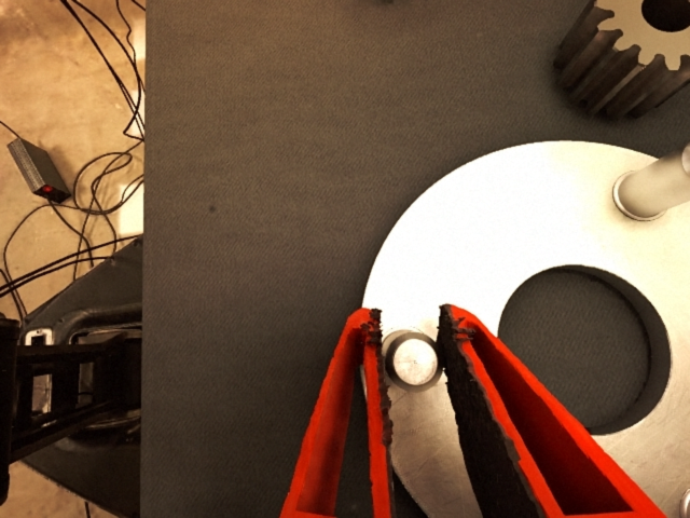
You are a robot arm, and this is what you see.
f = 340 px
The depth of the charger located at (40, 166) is forty-three inches.
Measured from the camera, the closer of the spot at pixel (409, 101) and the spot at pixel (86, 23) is the spot at pixel (409, 101).
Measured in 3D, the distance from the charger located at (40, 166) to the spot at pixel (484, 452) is fifty-eight inches.
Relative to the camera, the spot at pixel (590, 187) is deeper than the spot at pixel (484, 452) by two inches.
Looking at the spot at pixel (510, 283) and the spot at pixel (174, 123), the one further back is the spot at pixel (174, 123).
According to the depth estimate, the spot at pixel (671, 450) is four inches from the camera.
